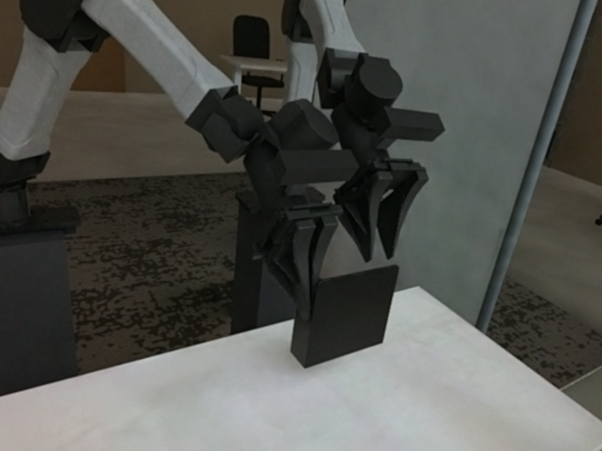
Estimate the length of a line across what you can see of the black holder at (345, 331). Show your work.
Actual span: about 13.4 cm
Opposite edges: (292, 331), (392, 298)
Span in the image = sqrt((392 - 292)^2 + (331 - 298)^2) = 105 px
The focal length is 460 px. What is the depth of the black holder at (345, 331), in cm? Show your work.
Depth = focal length * actual span / span in the image = 460 * 13.4 / 105 = 58.7 cm
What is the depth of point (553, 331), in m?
2.240
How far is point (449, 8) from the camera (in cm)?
129.3
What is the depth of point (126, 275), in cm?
213.5
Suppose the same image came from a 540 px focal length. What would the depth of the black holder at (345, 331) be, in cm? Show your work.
Depth = focal length * actual span / span in the image = 540 * 13.4 / 105 = 68.9 cm
